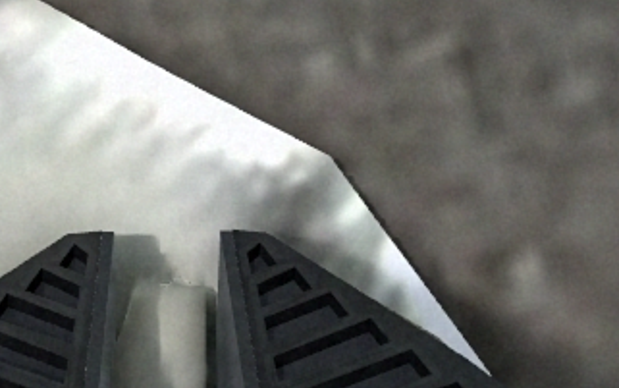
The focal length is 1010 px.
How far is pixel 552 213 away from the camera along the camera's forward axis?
4.79 inches

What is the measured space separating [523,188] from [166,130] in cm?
4.3

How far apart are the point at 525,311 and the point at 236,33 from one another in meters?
0.047

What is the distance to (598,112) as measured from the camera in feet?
0.402

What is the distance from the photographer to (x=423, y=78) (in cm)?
12.1

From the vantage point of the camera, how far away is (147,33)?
0.119 m

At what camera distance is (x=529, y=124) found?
122mm

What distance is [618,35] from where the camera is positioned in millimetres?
123

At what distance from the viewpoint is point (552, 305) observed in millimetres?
121

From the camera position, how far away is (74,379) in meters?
0.071

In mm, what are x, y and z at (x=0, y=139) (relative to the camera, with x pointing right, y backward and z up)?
(-31, -99, 6)

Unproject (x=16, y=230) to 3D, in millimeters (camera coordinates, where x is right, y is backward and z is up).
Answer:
(-29, -97, -4)

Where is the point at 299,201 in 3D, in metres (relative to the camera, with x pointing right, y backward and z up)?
(-0.001, -0.109, -0.001)

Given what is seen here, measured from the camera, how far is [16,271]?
0.083 meters
